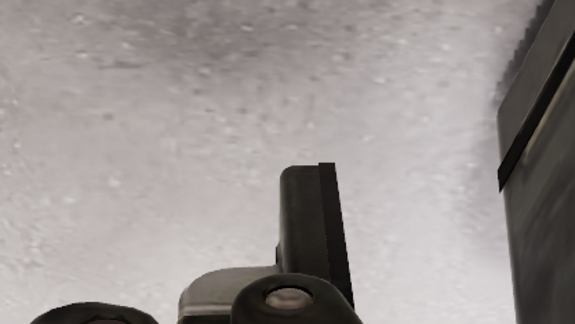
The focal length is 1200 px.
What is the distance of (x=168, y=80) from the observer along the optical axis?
0.46 m

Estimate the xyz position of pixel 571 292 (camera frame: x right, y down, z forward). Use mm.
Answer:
(77, 36, 326)

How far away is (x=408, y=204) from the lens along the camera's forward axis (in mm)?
493

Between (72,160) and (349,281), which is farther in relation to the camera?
(72,160)

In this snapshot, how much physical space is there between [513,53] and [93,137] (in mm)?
168

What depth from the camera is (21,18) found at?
44.4 cm

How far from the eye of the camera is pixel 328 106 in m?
0.46

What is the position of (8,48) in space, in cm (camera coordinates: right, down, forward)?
(-10.5, -4.3, 45.3)

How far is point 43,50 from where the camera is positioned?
1.486 ft

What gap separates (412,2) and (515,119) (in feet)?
0.18

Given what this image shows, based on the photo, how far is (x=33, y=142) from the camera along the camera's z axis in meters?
0.48

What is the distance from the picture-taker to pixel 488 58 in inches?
17.42

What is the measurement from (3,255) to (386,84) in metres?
0.19

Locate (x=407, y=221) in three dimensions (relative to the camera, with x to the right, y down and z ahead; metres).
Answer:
(0.050, 0.025, 0.499)

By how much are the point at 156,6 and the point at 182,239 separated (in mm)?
119

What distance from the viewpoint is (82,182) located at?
19.54 inches

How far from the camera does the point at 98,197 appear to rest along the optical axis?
501 millimetres

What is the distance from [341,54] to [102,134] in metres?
0.10

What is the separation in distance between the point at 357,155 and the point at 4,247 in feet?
0.54
